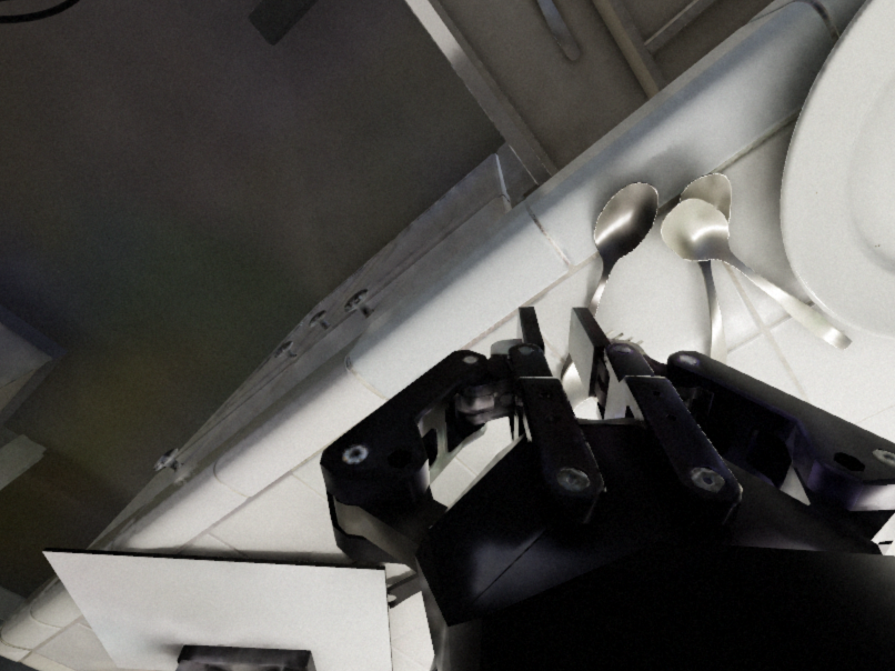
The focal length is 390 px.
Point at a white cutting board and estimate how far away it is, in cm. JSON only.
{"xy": [249, 597], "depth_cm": 35.8}
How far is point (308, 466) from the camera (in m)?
0.300
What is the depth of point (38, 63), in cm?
100.4
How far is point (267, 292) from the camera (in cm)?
126.3
